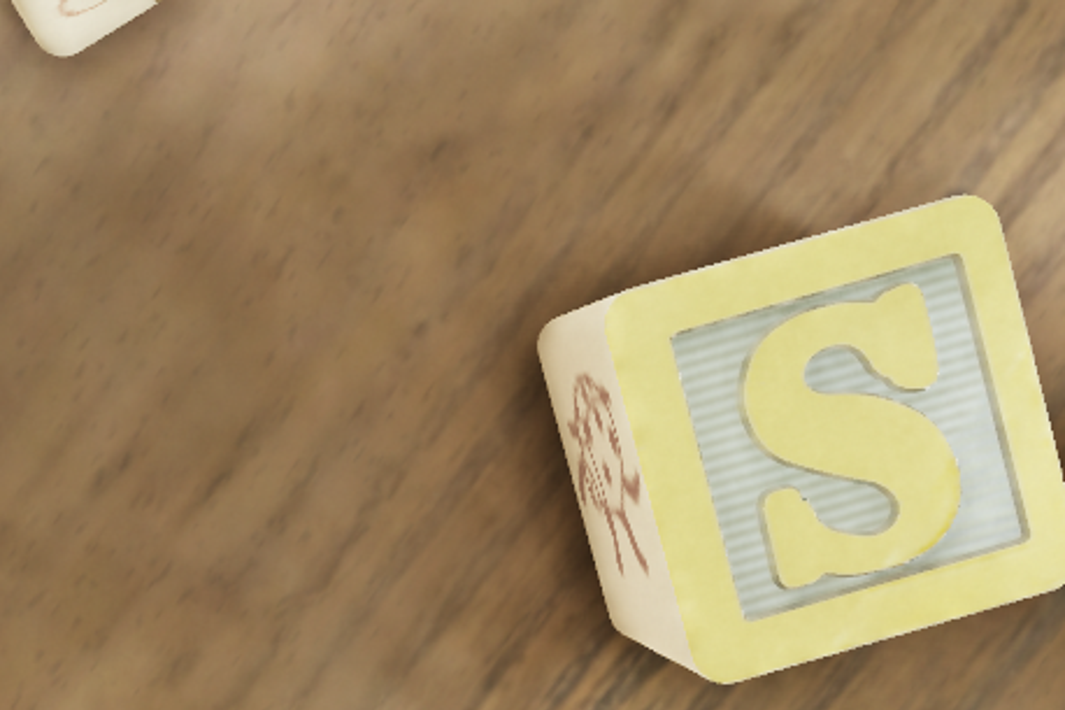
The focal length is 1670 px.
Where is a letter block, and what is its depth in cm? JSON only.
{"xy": [866, 352], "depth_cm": 12.2}
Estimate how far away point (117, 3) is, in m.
0.14
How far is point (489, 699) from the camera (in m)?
0.15
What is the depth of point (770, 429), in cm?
12.2
